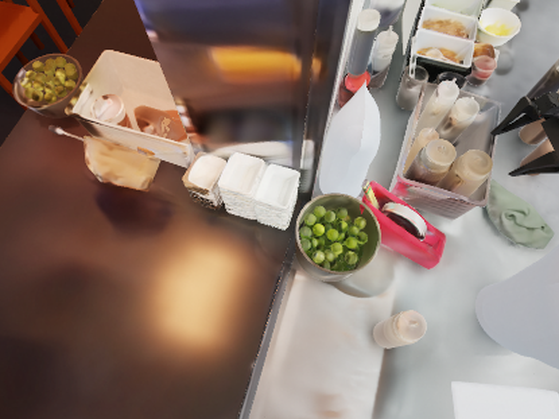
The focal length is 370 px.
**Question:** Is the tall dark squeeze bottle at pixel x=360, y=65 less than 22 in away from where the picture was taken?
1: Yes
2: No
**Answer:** 2

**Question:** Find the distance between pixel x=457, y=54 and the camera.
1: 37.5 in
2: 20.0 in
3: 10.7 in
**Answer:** 1

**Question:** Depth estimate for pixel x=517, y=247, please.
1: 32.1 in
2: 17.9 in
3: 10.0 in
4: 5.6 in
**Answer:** 1

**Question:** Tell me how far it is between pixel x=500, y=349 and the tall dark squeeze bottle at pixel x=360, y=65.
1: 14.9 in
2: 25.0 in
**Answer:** 2

